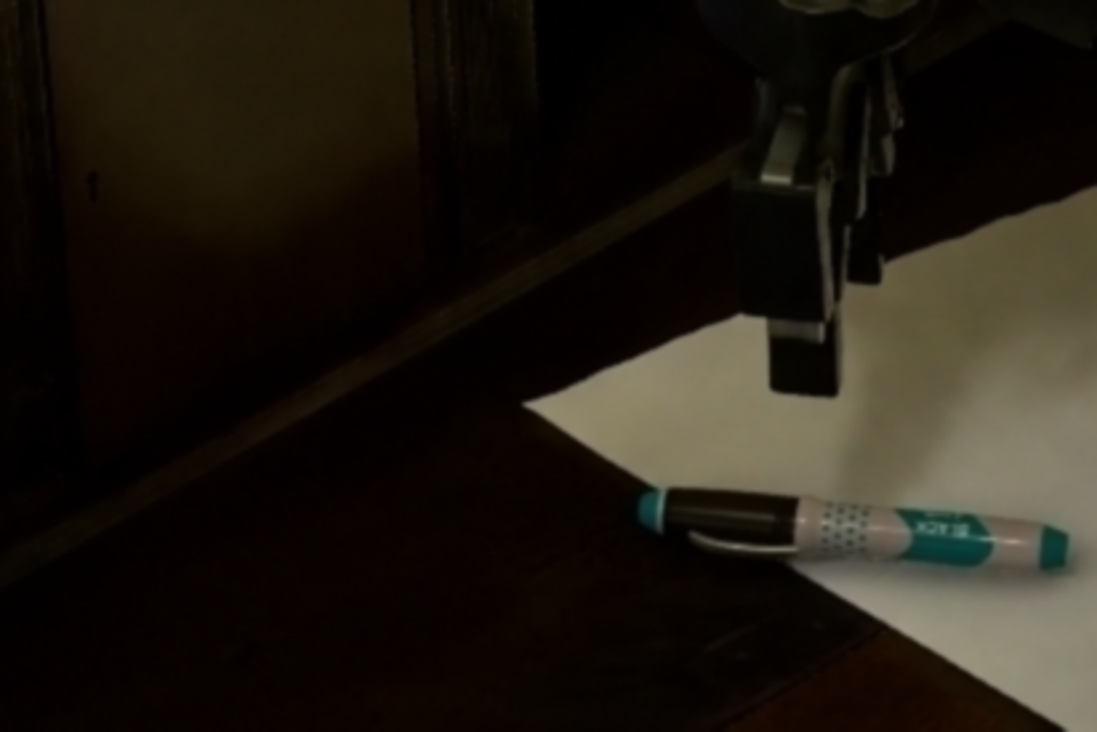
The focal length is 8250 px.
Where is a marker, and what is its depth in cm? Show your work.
Position in the image: (1018, 552)
Edges: (796, 524), (1070, 546)
Size in the image = √((1070 - 796)² + (546 - 524)²) = 275 px
Physical size ≈ 8.7 cm
Distance from the camera = focal length · physical size / size in the image = 8250 · 8.7 / 275 = 261.0 cm
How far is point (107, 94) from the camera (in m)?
2.64
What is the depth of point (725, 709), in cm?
258.3
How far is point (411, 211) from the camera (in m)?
2.76
